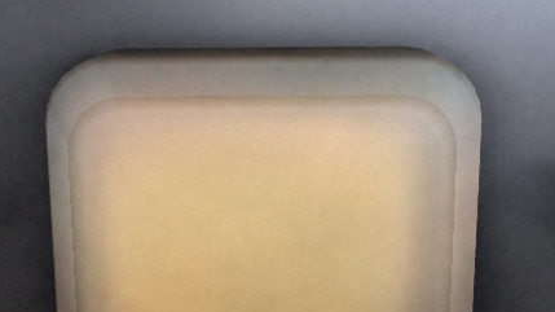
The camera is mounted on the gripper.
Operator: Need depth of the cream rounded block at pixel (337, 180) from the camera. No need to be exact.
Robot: It's about 0.07 m away.
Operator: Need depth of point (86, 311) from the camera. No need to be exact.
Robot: It's about 0.07 m away.
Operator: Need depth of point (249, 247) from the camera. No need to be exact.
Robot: It's about 0.07 m away.
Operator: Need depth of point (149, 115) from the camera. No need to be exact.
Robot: It's about 0.07 m away.
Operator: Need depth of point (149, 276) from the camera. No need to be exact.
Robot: It's about 0.07 m away.
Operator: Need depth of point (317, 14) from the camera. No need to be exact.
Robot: It's about 0.08 m away.
